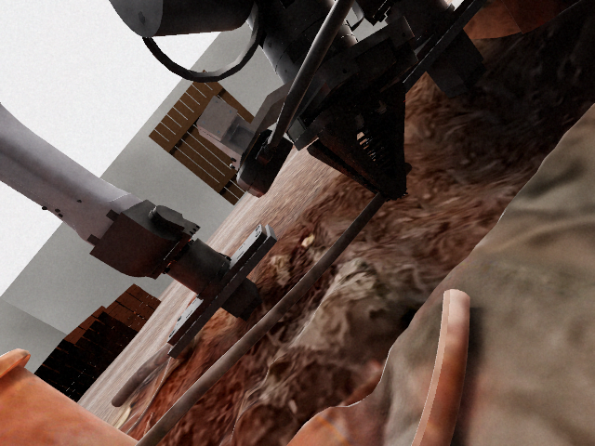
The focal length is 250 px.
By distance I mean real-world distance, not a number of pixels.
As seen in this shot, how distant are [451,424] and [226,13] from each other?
0.197 meters

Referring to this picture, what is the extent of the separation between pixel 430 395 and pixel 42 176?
1.218 ft

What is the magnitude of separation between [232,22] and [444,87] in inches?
14.24

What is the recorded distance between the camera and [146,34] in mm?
129

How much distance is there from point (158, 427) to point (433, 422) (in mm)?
158

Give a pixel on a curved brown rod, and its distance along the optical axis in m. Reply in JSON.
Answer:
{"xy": [443, 415], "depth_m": 0.061}

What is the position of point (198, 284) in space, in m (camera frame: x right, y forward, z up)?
(-0.131, 0.334, -0.082)

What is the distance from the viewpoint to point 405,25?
0.472ft

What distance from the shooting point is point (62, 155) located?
11.51 inches

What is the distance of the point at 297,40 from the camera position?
0.514ft

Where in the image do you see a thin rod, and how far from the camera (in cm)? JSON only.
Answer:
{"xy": [244, 346], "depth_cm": 16.3}

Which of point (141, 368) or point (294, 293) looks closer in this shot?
point (294, 293)

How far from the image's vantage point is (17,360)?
0.243 m

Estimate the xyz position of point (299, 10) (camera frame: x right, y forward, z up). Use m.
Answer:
(0.001, 0.152, 0.128)

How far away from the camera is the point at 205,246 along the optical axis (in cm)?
35.2

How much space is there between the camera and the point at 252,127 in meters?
0.153

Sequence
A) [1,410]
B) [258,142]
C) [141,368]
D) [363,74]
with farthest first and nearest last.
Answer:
[141,368] → [1,410] → [258,142] → [363,74]

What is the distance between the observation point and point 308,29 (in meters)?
0.154

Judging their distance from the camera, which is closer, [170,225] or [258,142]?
[258,142]
